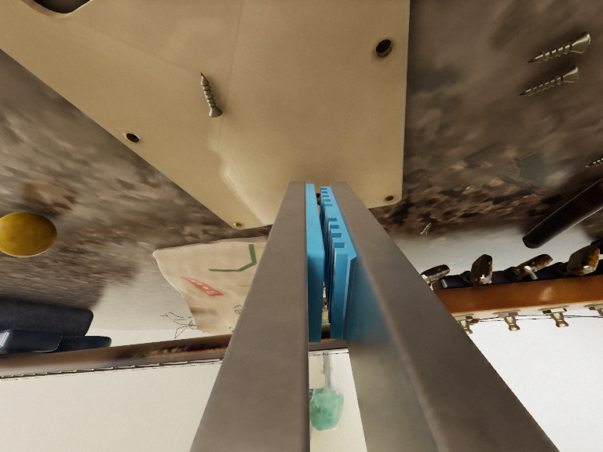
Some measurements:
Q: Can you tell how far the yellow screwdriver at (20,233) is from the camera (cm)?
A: Approx. 11.6 centimetres.
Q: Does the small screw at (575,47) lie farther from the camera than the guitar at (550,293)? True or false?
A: False.
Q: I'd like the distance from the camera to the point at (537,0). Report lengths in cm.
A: Approx. 4.9 centimetres.
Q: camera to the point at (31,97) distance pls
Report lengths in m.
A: Approx. 0.069 metres.
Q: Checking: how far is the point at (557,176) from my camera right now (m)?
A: Approx. 0.097 metres.
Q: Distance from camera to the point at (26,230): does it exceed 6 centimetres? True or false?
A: True.
